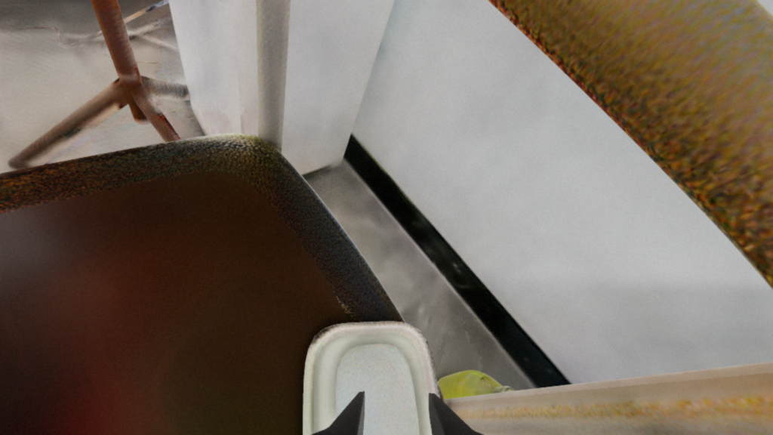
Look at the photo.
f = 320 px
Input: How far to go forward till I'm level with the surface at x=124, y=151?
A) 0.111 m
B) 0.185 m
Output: B) 0.185 m
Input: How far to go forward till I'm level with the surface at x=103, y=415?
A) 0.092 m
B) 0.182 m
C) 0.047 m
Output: A) 0.092 m
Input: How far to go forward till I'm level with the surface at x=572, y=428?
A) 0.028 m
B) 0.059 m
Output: B) 0.059 m
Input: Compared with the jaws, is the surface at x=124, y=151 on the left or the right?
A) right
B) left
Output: B) left
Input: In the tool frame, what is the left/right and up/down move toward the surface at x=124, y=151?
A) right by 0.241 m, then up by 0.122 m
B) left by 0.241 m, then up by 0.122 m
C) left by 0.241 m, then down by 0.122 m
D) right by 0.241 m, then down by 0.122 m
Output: B) left by 0.241 m, then up by 0.122 m
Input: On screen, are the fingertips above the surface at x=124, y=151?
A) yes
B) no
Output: B) no
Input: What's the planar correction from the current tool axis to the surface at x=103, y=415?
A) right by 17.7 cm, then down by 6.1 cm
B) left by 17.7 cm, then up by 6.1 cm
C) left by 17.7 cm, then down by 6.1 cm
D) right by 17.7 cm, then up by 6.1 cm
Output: C) left by 17.7 cm, then down by 6.1 cm
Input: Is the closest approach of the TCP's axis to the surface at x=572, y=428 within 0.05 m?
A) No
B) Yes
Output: A) No
